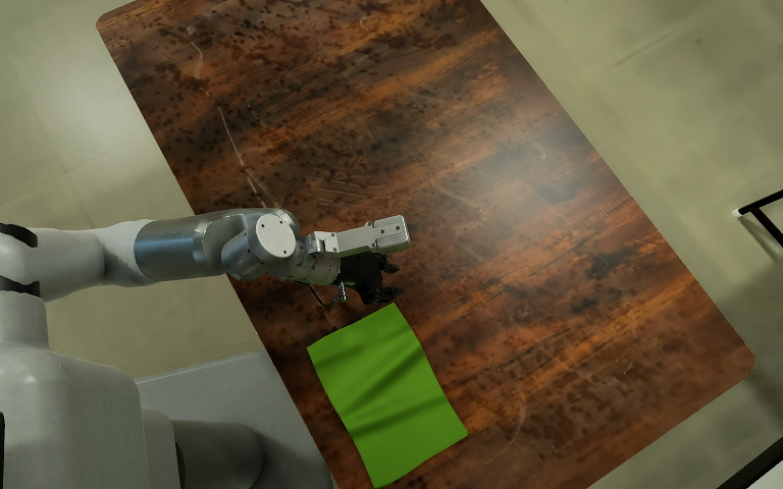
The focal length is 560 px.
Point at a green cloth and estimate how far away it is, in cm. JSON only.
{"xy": [384, 380], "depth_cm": 92.9}
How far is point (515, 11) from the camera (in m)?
2.08
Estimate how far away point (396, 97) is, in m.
1.10
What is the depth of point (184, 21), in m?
1.14
